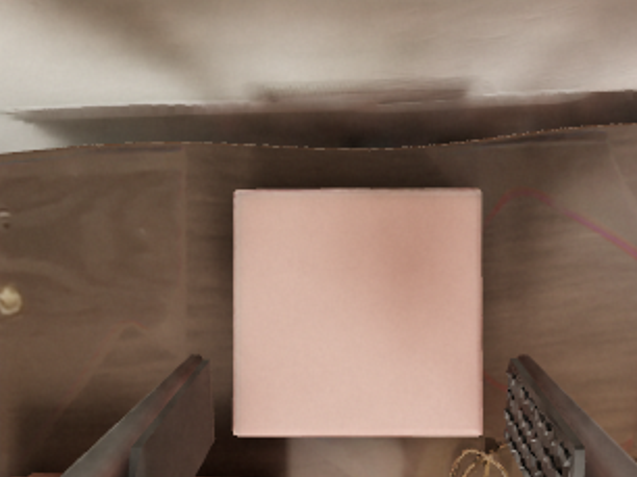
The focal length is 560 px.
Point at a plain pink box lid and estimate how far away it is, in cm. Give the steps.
Location: (350, 286)
Edges: (233, 311), (480, 311)
Span in pixels = 480 − 233 = 247 px
True span ≈ 7.3 cm
Depth = focal length × true span ÷ span in pixels = 560 × 7.3 ÷ 247 = 16.6 cm
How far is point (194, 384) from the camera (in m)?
0.139
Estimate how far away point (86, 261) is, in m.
0.195
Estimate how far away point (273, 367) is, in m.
0.164
